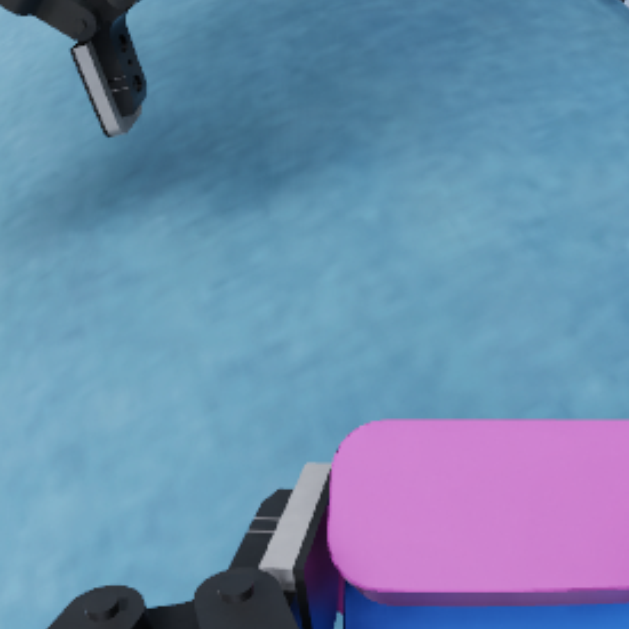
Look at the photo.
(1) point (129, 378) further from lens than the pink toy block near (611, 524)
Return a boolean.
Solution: true
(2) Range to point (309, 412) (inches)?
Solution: 9.3in
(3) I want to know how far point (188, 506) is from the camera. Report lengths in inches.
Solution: 9.0in
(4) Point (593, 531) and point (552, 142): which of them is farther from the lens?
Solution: point (552, 142)
